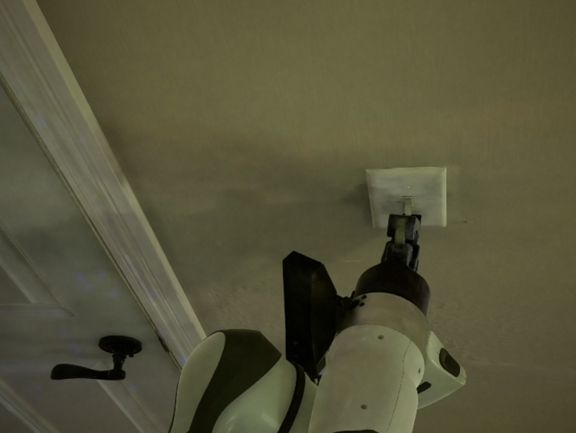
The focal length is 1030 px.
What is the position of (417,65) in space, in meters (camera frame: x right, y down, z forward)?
(0.114, -0.132, 0.906)

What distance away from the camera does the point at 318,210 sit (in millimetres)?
1144

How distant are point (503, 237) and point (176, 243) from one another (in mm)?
382

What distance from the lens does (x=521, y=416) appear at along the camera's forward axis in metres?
1.736

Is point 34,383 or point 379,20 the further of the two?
point 34,383

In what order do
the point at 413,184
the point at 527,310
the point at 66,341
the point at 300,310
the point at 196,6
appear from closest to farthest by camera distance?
1. the point at 196,6
2. the point at 300,310
3. the point at 413,184
4. the point at 527,310
5. the point at 66,341

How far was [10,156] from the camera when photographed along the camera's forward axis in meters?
1.077

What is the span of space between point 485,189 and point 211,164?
0.945 ft

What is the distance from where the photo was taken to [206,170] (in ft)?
3.537

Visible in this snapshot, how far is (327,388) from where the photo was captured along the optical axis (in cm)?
87.7

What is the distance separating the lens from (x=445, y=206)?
43.93 inches

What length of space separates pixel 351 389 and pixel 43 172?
0.440 metres

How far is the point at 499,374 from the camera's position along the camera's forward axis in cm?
156.7

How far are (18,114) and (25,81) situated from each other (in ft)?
0.251

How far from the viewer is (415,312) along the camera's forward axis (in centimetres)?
95.1

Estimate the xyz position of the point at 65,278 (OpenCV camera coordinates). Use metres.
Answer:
(-0.288, 0.080, 1.340)

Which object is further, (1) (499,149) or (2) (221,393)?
(1) (499,149)

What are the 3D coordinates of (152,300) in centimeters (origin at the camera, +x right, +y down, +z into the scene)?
(-17.8, 11.0, 135.9)

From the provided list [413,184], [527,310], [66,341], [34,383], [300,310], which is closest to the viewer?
[300,310]

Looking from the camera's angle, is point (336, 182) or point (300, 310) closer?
point (300, 310)

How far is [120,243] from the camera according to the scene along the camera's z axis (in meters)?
1.217

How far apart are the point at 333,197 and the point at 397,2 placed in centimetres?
32.3

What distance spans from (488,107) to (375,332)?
0.769 ft
